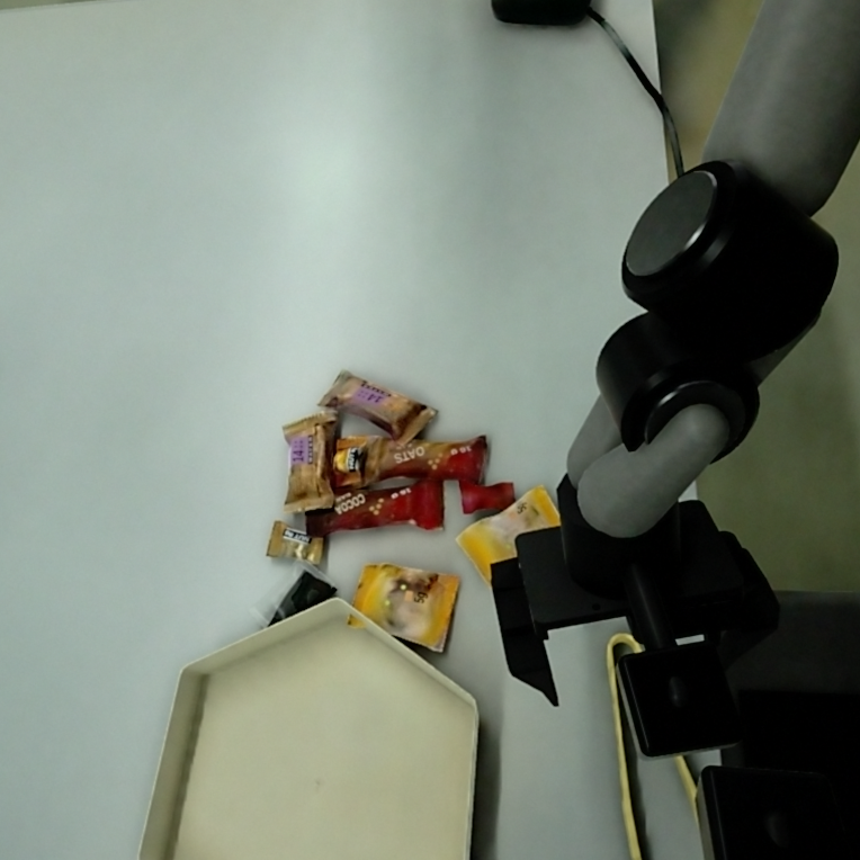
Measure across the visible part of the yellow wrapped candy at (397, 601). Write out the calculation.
True size: about 6.6 cm
Edges: (356, 591), (450, 614)
Apparent size = sqrt((450 - 356)^2 + (614 - 591)^2) = 97 px
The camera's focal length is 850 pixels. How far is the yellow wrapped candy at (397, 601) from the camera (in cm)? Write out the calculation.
Distance from the camera = focal length * true size / apparent size = 850 * 6.6 / 97 = 57.8 cm
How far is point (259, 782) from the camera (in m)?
0.553
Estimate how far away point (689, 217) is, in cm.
32.0
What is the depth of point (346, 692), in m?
0.569
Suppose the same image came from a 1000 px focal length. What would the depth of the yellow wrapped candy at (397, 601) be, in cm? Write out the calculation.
Distance from the camera = focal length * true size / apparent size = 1000 * 6.6 / 97 = 68.0 cm
